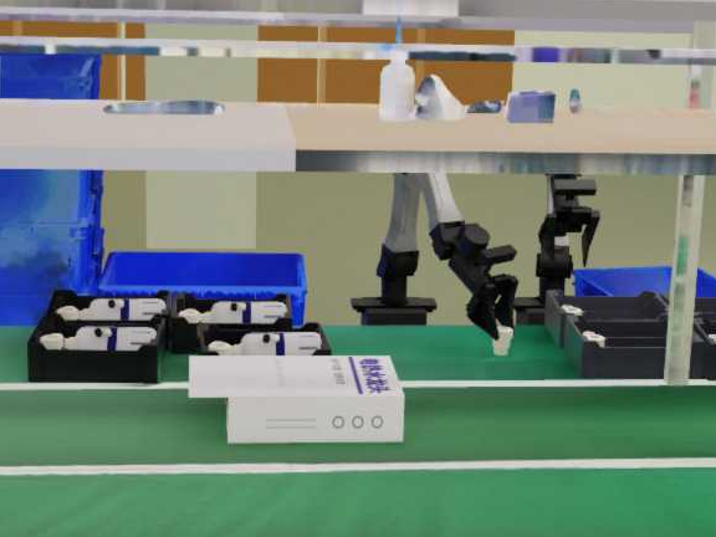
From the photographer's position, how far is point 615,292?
4220mm

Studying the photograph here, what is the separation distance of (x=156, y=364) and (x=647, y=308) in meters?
1.15

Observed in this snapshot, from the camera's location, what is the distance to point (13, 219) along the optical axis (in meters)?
3.62

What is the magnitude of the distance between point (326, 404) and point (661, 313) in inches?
40.45

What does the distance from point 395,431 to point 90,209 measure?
1160 mm

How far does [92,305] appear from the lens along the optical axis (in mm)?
3486

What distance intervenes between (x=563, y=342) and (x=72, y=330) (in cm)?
104.9

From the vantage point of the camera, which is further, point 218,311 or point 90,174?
point 90,174

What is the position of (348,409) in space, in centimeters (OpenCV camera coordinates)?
(-1.7, 25.3, 292.6)

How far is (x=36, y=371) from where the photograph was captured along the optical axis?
3.22m

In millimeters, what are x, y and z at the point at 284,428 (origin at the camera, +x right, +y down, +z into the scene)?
(-133, 286, 2923)

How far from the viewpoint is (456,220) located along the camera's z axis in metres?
3.58

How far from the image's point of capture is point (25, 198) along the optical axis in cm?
361.0

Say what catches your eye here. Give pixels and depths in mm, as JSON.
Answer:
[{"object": "black tray", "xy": [643, 349], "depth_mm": 3330}]

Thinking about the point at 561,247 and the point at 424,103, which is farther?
the point at 561,247

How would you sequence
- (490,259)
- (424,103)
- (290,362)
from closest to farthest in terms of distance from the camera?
1. (424,103)
2. (290,362)
3. (490,259)

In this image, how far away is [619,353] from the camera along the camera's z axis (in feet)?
10.92

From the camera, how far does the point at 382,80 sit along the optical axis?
2.91 meters
